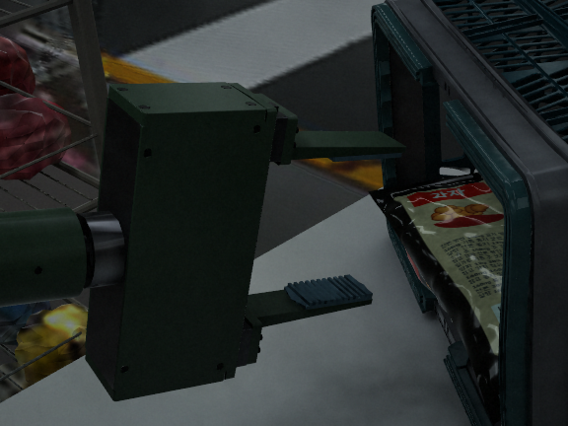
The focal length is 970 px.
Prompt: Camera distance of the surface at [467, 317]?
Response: about 59.4 cm

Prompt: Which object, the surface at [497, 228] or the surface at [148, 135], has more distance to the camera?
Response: the surface at [497, 228]

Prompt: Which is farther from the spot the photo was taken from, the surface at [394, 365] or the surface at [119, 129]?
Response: the surface at [394, 365]

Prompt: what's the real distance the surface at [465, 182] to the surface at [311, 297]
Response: about 23.4 cm

